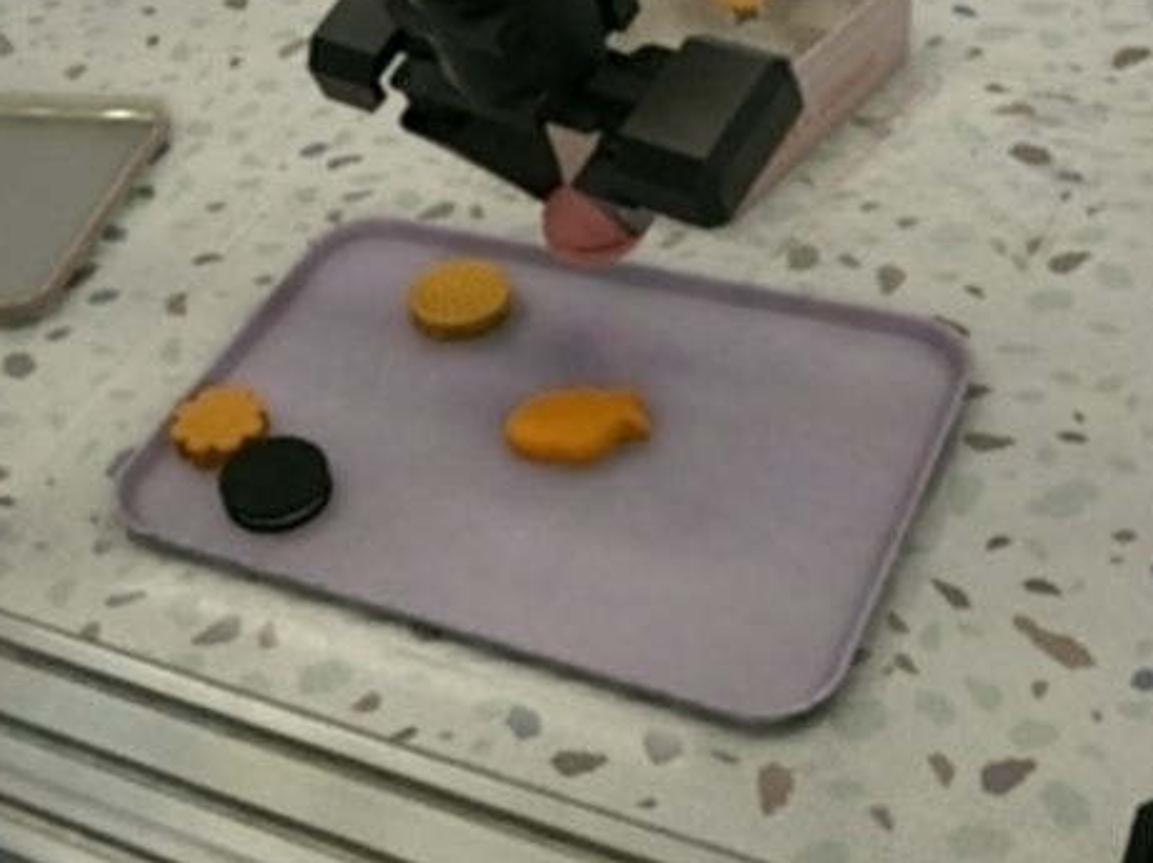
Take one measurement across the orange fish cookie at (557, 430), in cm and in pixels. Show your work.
Actual size ≈ 5.6 cm
Endpoints: (505, 439), (644, 416)
Size in the image = √((644 - 505)² + (439 - 416)²) = 141 px
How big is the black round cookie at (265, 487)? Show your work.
Actual size ≈ 4.5 cm
Endpoints: (222, 502), (329, 466)
Size in the image = √((329 - 222)² + (502 - 466)²) = 113 px
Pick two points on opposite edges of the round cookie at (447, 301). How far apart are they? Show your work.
Actual size ≈ 4.6 cm
Endpoints: (408, 301), (512, 301)
Size in the image = 512 - 408 = 104 px
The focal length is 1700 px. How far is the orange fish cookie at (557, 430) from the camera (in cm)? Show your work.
Depth = focal length · actual size / size in the image = 1700 · 5.6 / 141 = 67.5 cm
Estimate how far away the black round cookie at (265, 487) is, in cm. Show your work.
Depth = focal length · actual size / size in the image = 1700 · 4.5 / 113 = 67.7 cm
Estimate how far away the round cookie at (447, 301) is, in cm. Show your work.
Depth = focal length · actual size / size in the image = 1700 · 4.6 / 104 = 75.2 cm
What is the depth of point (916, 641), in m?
0.59
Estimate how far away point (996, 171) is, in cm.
78.0
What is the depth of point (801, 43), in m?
0.83
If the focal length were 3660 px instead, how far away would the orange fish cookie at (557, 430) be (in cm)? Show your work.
Depth = focal length · actual size / size in the image = 3660 · 5.6 / 141 = 145.4 cm
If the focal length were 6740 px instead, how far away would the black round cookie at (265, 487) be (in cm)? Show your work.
Depth = focal length · actual size / size in the image = 6740 · 4.5 / 113 = 268.4 cm
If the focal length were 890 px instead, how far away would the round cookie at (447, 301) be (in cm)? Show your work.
Depth = focal length · actual size / size in the image = 890 · 4.6 / 104 = 39.4 cm
